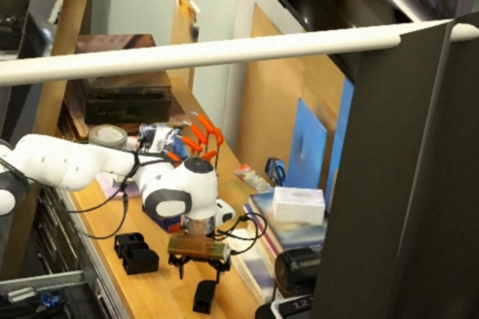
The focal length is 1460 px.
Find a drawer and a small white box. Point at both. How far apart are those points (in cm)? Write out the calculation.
Drawer: pixel (96, 290), depth: about 382.1 cm
Small white box: pixel (296, 211), depth: about 362.2 cm
Gap in the image plane: about 55.2 cm
Depth gap = 382.1 - 362.2 = 19.9 cm
Total distance = sqrt(gap in the image plane^2 + depth gap^2) = sqrt(55.2^2 + 19.9^2) = 58.7 cm
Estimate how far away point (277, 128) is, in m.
4.706
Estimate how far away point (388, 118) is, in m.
2.204
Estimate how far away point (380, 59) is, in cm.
216.8
